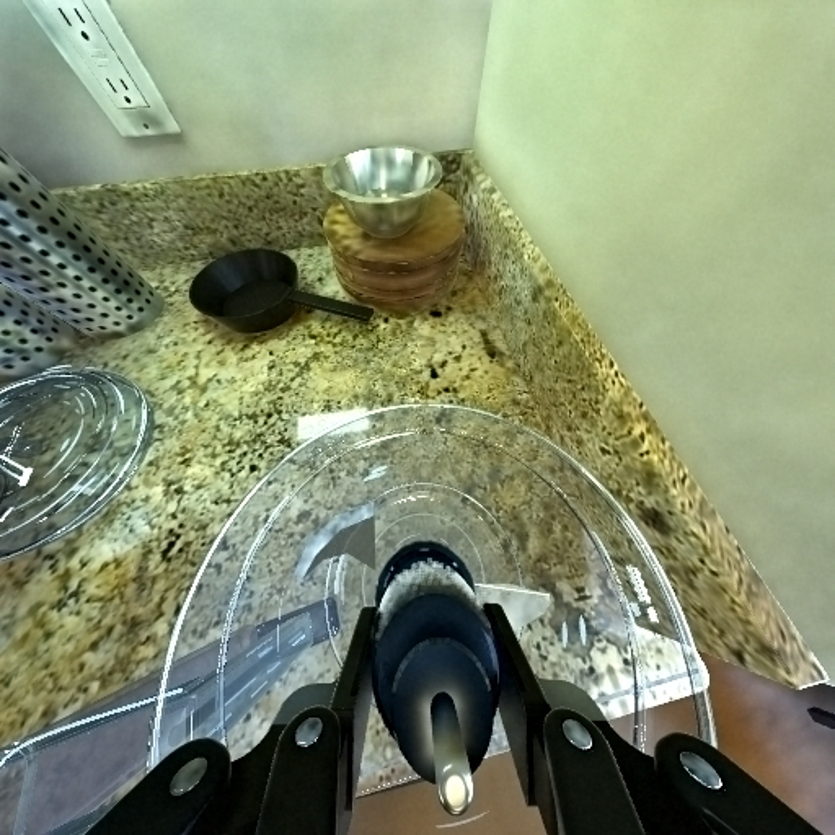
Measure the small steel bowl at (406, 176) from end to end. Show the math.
Real span ≈ 12.0 cm
Edges: (354, 149), (421, 216)
Span in pixels = √((421 - 354)² + (216 - 149)²) = 95 px
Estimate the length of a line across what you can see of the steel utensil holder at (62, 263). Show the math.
Real span ≈ 10.6 cm
Edges: (21, 294), (85, 225)
Span in pixels = √((85 - 21)² + (294 - 225)²) = 94 px
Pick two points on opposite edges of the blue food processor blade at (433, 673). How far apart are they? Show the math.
Real span ≈ 3.3 cm
Edges: (372, 649), (498, 700)
Span in pixels = √((498 - 372)² + (700 - 649)²) = 136 px
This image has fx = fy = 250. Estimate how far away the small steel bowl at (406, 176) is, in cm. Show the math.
Distance = focal length × real span / span in pixels = 250 × 12.0 / 95 = 31.6 cm
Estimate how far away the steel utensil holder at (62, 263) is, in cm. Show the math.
Distance = focal length × real span / span in pixels = 250 × 10.6 / 94 = 28.2 cm
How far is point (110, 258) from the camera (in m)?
0.32
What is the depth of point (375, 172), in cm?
32.6
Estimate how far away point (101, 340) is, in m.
0.36
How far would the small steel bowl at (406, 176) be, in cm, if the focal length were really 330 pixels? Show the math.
Distance = focal length × real span / span in pixels = 330 × 12.0 / 95 = 41.7 cm
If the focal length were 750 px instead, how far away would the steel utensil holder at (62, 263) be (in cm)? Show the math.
Distance = focal length × real span / span in pixels = 750 × 10.6 / 94 = 84.6 cm
